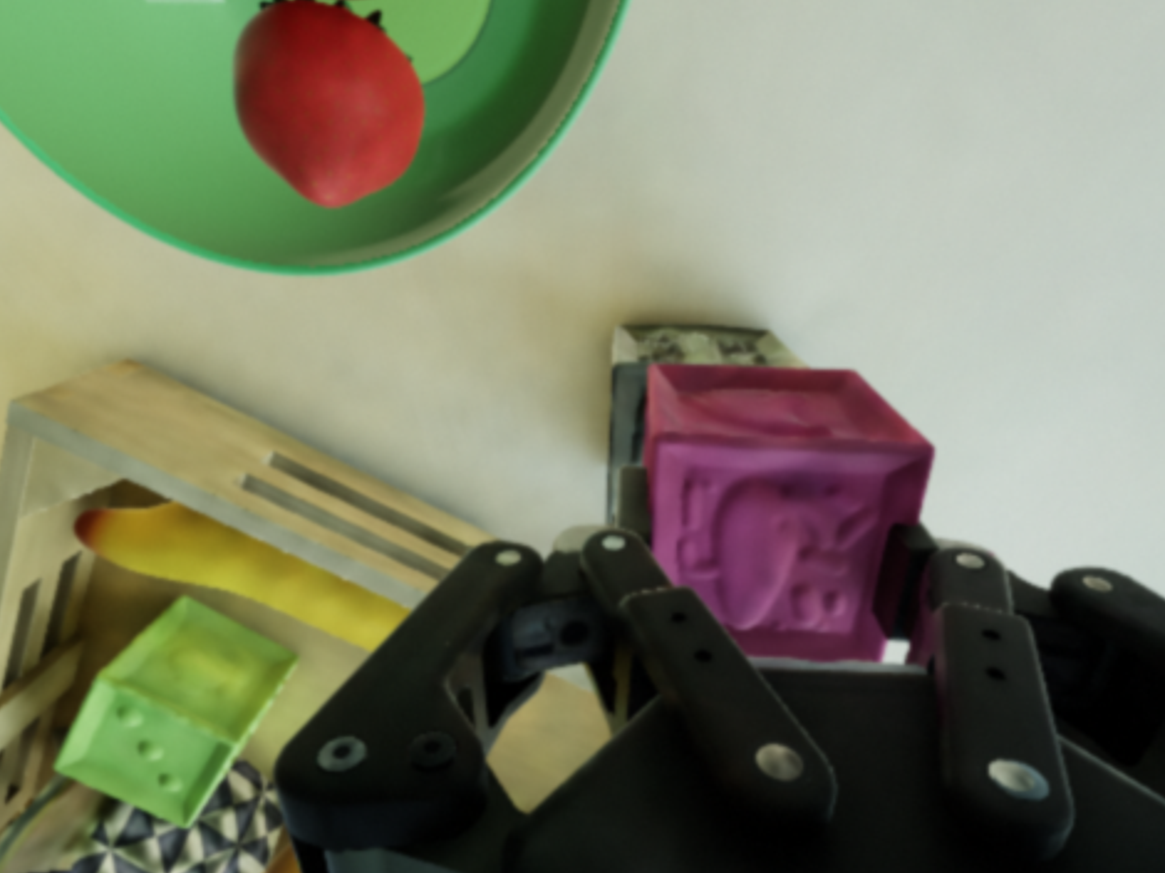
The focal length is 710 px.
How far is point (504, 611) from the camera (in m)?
0.115
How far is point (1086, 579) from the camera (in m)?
0.119
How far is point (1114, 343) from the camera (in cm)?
24.1
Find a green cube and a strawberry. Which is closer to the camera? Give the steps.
Green cube: pixel (216, 685), depth ≈ 27.4 cm
Strawberry: pixel (296, 85), depth ≈ 16.3 cm
Comparison: 16.3 < 27.4
Closer to the camera: strawberry
